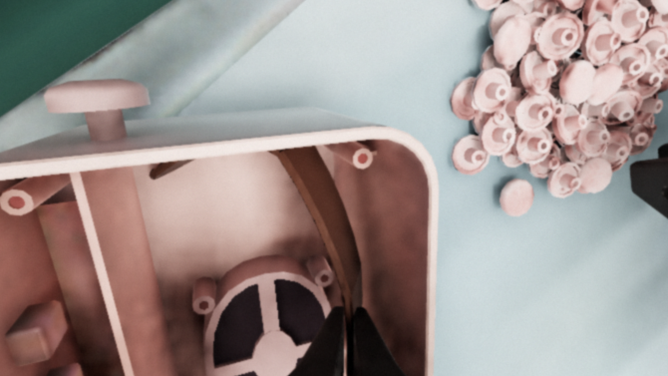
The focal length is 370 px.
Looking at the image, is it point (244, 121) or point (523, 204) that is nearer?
point (244, 121)

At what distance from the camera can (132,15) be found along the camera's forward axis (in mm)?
123

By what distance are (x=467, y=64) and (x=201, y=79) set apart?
0.305 feet

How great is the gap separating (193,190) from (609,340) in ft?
0.799

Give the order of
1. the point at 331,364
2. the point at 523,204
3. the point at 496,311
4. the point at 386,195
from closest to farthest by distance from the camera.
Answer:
the point at 331,364
the point at 386,195
the point at 523,204
the point at 496,311

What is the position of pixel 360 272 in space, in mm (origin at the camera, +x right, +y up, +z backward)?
(8, -25, -112)

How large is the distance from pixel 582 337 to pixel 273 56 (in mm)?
221

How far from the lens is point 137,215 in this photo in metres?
0.108

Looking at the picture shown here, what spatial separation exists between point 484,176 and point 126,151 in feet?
0.440

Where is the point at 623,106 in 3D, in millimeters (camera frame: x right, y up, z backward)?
(114, 32, -141)

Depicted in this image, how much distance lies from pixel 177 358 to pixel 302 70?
0.349 ft

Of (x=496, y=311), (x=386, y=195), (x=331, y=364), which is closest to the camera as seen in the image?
(x=331, y=364)

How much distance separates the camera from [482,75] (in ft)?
0.420

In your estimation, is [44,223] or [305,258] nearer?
[44,223]

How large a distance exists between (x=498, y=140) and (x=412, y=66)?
0.138 ft

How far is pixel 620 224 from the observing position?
0.188m

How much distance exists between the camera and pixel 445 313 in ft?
0.553

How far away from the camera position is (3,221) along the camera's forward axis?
78mm

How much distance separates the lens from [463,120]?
0.142 m

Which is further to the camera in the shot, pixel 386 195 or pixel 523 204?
pixel 523 204

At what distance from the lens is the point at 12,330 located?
0.075 m

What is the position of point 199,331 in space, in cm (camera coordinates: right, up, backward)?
(-4.6, -4.9, -13.1)

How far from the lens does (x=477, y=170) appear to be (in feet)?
0.475
